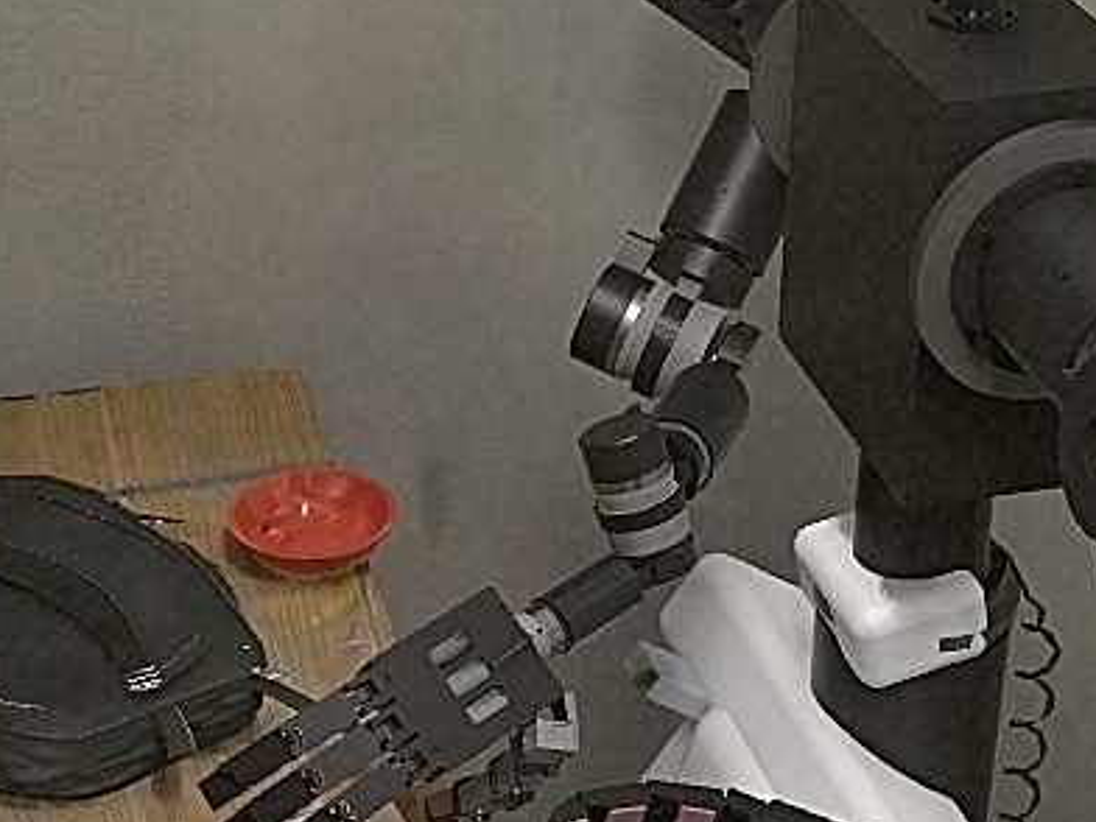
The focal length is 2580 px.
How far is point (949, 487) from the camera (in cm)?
199.9
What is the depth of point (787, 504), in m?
3.074
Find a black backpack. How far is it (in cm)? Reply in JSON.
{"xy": [90, 675], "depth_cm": 224.9}
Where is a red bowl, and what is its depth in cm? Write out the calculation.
Location: (275, 515)
Edge pixels: (227, 521), (394, 521)
Apparent size = 394 − 227 = 167 px
Actual size ≈ 16.1 cm
Distance = focal length × actual size ÷ apparent size = 2580 × 16.1 ÷ 167 = 248.7 cm
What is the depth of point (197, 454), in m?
2.689
